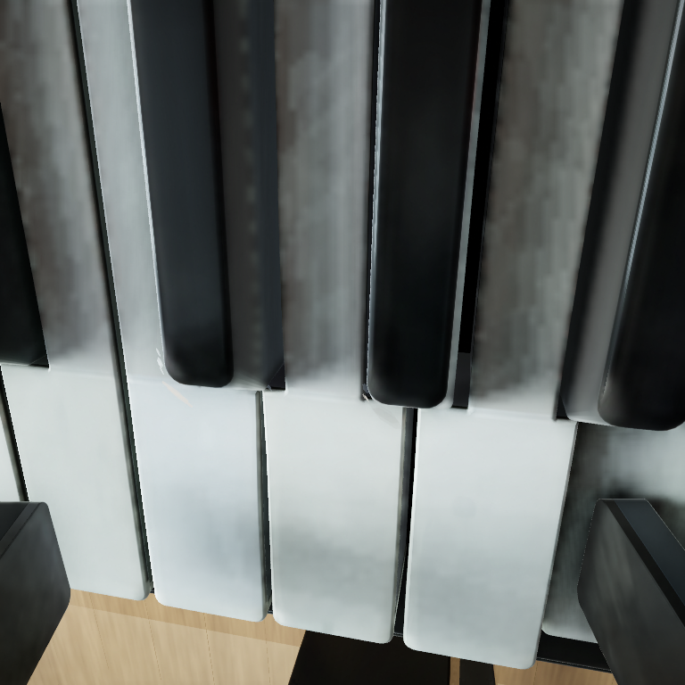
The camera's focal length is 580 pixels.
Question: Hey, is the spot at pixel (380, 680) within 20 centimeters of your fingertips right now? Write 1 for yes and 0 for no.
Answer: 0

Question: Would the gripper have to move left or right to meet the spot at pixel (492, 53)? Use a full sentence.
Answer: From the hand's current position, the spot at pixel (492, 53) is to the right.

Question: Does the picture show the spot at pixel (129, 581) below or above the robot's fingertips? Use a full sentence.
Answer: In the picture, the spot at pixel (129, 581) is below the robot's fingertips.

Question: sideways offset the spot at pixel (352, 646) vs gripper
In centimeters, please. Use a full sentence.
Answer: Taken left-right from the claw, the spot at pixel (352, 646) is located 1.0 centimeters right.

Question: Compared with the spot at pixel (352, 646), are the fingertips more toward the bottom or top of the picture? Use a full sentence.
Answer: The fingertips are nearer the top of the picture than the spot at pixel (352, 646).

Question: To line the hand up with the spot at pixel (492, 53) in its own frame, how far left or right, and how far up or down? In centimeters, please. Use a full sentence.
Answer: The alignment correction needed for the spot at pixel (492, 53) in the gripper frame is 2.9 centimeters right and 7.4 centimeters up.

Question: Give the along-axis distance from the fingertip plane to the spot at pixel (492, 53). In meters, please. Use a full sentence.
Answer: In the pointing direction, the distance still to close between the jaws and the spot at pixel (492, 53) is 0.025 meters.

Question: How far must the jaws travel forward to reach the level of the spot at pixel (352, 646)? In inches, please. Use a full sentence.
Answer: In the pointing direction, the distance still to close between the jaws and the spot at pixel (352, 646) is 7.6 inches.

